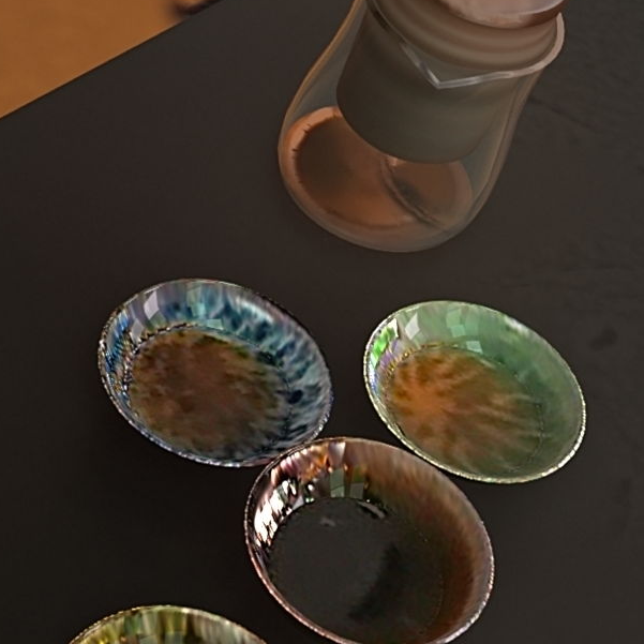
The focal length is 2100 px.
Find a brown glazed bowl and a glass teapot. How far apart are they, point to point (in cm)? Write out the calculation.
Brown glazed bowl: at (376, 503), depth: about 72.4 cm
Glass teapot: at (430, 152), depth: about 80.2 cm
Gap across the image: about 12.2 cm
Depth gap = 80.2 - 72.4 = 7.8 cm
Straight-line distance = sqrt(gap across the image^2 + depth gap^2) = sqrt(12.2^2 + 7.8^2) = 14.5 cm
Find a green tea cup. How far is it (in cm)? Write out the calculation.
Location: (430, 393)
Edges: (374, 332), (573, 454)
Size in the image = sqrt((573 - 374)^2 + (454 - 332)^2) = 233 px
Physical size: about 8.5 cm
Depth = focal length * physical size / size in the image = 2100 * 8.5 / 233 = 76.6 cm
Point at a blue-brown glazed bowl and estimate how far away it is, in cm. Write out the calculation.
Location: (240, 389)
Edges: (100, 336), (329, 413)
Size in the image = sqrt((329 - 100)^2 + (413 - 336)^2) = 242 px
Physical size: about 8.5 cm
Depth = focal length * physical size / size in the image = 2100 * 8.5 / 242 = 73.8 cm
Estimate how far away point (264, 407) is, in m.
0.75
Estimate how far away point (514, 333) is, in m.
0.80
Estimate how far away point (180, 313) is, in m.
0.77
